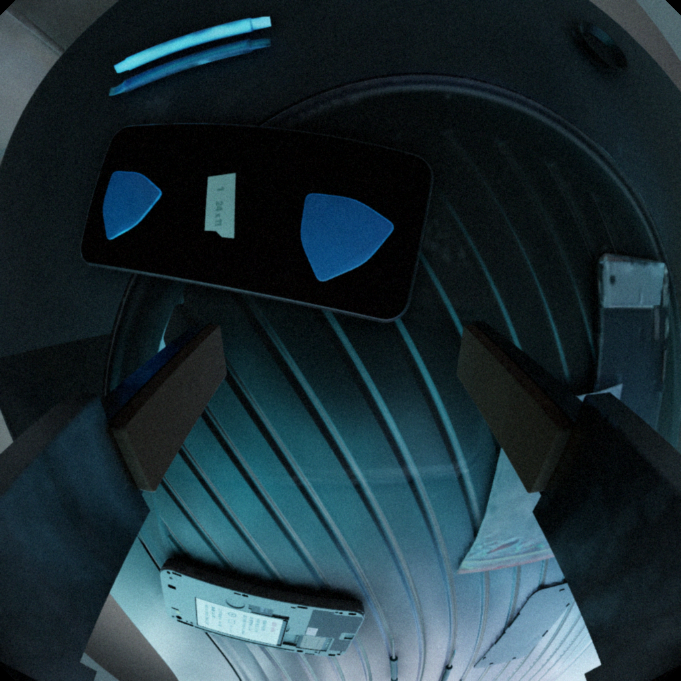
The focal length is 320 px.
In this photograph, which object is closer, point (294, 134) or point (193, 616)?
point (294, 134)

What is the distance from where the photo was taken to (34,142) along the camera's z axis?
0.103m

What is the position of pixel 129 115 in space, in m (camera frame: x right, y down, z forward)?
(-0.101, -0.108, 0.106)

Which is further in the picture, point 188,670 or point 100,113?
point 188,670

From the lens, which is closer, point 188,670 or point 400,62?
point 400,62

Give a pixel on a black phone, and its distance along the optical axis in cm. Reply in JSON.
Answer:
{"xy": [331, 165], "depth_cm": 10.4}

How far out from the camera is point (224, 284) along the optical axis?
109mm

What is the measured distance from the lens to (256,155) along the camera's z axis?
10.3 cm

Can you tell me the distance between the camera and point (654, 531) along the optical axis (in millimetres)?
19

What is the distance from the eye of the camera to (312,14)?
0.332 ft

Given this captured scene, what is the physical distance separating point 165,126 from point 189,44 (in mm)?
54

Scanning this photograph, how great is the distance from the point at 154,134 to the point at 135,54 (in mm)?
63

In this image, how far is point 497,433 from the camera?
0.060 metres

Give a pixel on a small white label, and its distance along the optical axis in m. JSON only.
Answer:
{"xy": [217, 200], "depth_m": 0.104}

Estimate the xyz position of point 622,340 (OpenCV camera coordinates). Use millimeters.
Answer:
(140, 0, 118)

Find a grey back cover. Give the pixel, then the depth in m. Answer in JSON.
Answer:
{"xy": [535, 616], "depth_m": 0.145}

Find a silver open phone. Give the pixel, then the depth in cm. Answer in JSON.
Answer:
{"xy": [330, 619], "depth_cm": 12.7}

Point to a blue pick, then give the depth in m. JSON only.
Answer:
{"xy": [330, 244], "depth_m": 0.106}

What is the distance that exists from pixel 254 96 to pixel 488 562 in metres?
0.252

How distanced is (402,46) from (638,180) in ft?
0.489

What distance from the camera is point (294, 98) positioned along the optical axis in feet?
0.355

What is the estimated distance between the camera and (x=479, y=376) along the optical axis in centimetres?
7.1
